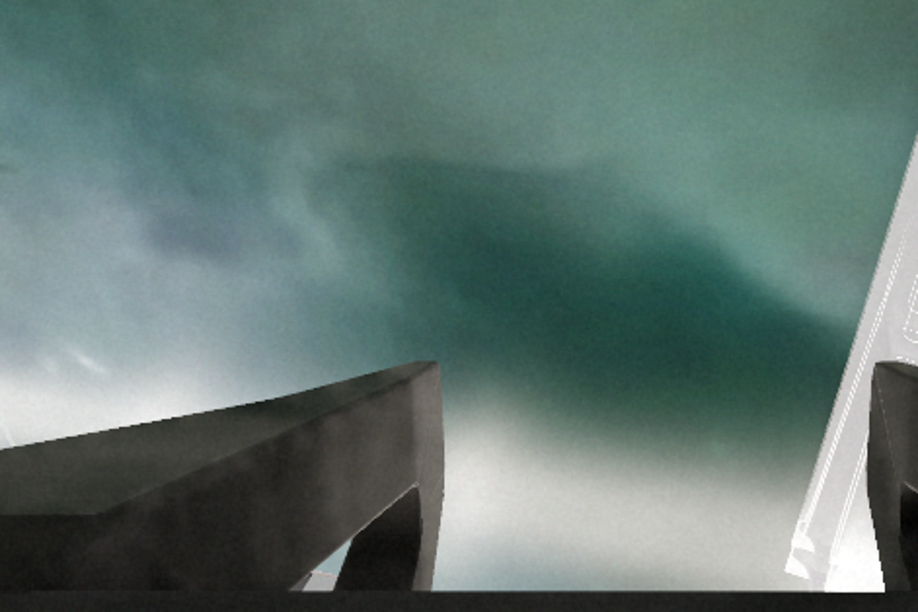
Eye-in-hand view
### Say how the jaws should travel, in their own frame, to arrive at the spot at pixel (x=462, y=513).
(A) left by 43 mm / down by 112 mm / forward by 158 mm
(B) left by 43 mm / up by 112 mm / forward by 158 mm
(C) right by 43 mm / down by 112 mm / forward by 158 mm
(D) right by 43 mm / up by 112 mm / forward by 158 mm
(A)

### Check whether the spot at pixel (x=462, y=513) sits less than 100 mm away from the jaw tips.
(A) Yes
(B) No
(B)

